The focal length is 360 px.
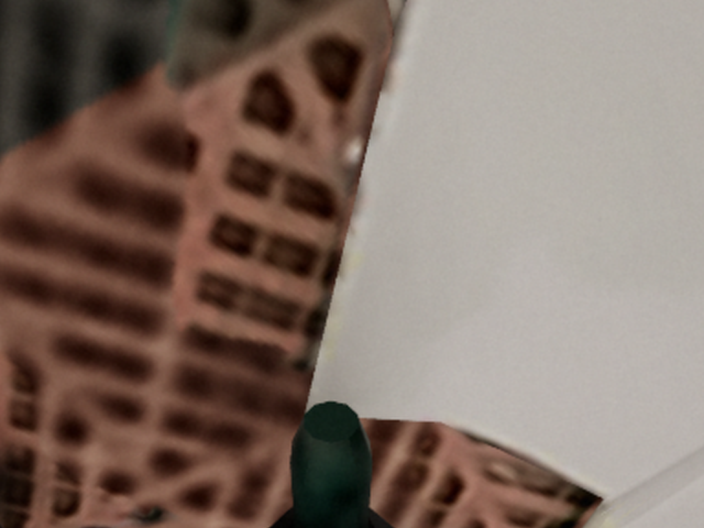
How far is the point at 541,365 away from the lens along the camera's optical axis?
0.19m

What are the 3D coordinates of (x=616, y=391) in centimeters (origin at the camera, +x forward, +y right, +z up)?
(20.1, 13.9, -6.9)

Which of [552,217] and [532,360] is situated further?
[532,360]

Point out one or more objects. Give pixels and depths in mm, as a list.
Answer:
- green screwdriver (327, 450): 115 mm

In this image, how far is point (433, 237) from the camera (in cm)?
17.2

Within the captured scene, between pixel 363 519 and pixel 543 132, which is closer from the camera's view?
pixel 363 519

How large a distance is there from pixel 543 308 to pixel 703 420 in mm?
125

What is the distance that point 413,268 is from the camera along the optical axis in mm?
176

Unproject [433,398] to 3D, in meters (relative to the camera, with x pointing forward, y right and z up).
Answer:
(0.199, 0.043, -0.075)

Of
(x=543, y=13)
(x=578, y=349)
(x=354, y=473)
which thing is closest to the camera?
(x=354, y=473)

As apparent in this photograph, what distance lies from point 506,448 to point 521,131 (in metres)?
0.18

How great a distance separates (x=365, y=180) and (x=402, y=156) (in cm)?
1.9

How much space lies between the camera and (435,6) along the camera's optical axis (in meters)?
0.15

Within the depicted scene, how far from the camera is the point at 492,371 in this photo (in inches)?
7.53

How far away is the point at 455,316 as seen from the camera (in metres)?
0.18

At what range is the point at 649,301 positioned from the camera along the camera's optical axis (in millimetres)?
177

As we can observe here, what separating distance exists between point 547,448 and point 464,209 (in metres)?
0.16

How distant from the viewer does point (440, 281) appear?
0.580 feet
